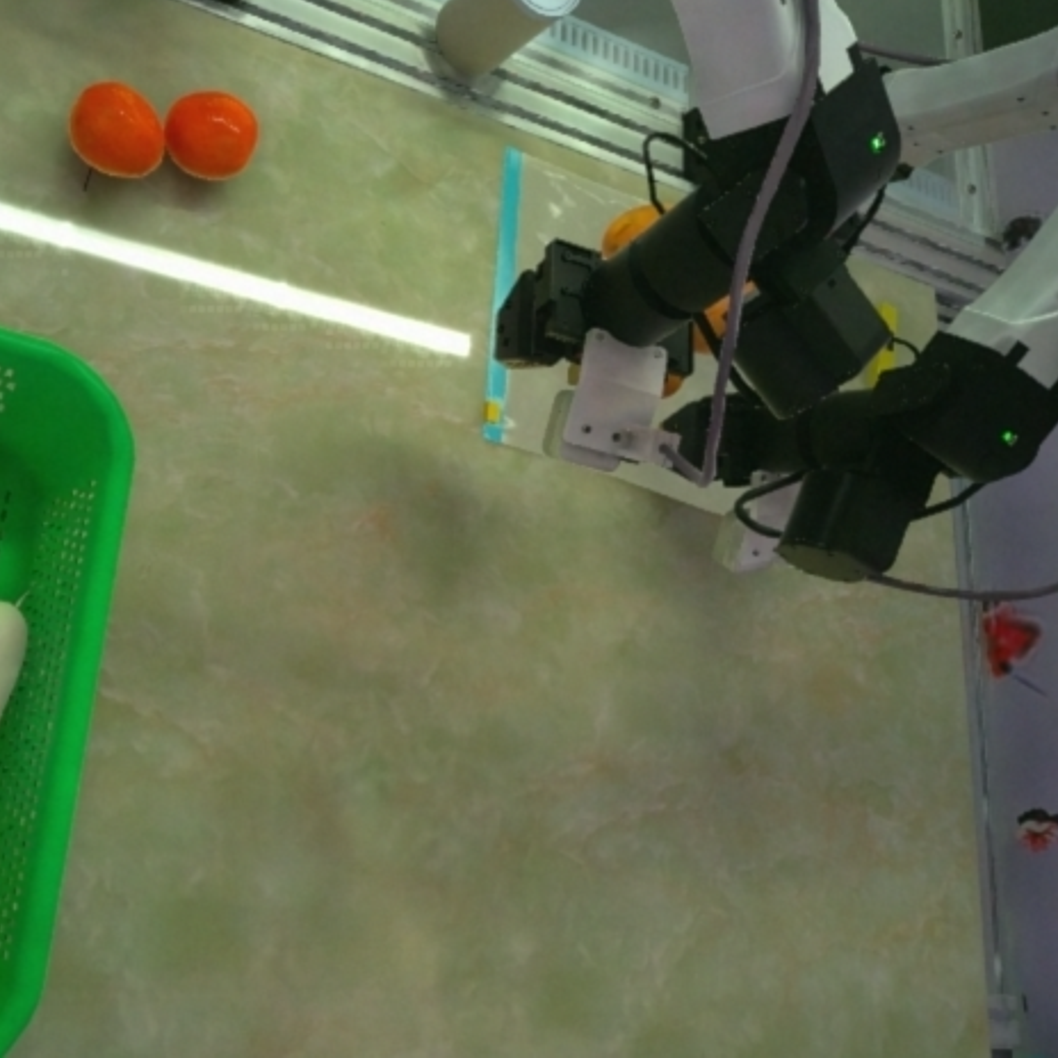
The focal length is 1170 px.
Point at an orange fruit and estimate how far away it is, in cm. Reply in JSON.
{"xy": [131, 140], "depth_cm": 71.9}
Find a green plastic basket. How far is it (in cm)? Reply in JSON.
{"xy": [74, 441], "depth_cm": 64.9}
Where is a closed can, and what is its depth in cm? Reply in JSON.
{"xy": [482, 17], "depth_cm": 86.3}
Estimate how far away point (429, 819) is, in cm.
76.4
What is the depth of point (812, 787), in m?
0.918
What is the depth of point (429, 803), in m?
0.767
